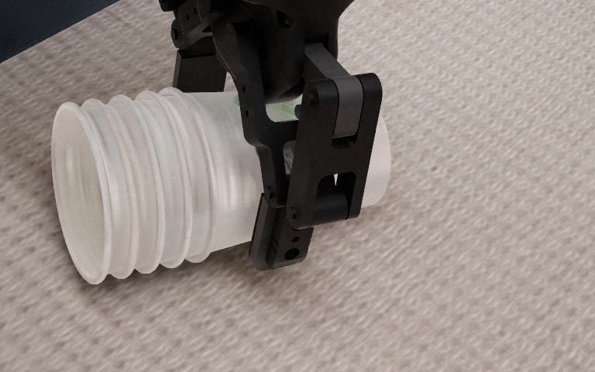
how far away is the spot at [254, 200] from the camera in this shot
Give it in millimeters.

approx. 455 millimetres

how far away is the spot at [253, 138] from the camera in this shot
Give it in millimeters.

approx. 421 millimetres

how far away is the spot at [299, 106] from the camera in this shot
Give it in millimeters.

approx. 394 millimetres

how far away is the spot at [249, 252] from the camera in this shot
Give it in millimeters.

approx. 457 millimetres

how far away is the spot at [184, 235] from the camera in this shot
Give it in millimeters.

approx. 444 millimetres

